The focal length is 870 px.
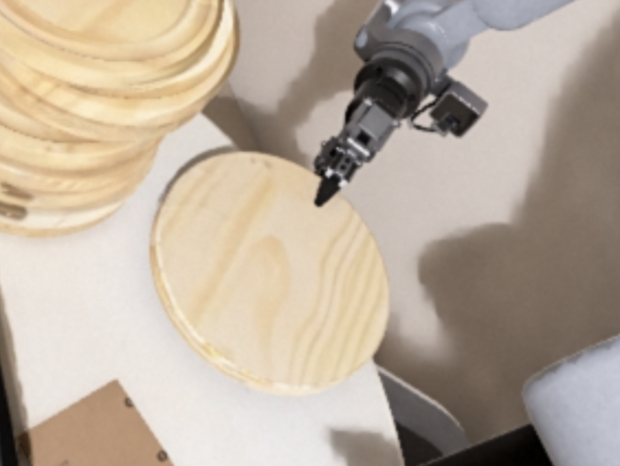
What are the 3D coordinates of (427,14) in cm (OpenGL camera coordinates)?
(12.0, 22.6, -90.6)

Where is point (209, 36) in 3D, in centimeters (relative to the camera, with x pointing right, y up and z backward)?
(-7.1, 14.0, -60.7)

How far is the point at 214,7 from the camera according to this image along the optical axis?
62.3cm

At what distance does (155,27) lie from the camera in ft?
1.921

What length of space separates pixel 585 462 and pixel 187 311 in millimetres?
302

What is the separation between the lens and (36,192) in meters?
0.591

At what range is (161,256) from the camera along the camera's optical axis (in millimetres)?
654

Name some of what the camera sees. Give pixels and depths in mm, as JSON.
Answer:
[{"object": "pale round wooden board", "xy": [264, 260], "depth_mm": 698}]

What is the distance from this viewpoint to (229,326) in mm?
655

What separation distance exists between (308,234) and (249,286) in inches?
3.18

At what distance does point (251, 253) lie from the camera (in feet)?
2.281

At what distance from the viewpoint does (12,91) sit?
0.557 metres

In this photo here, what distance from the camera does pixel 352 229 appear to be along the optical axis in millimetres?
758
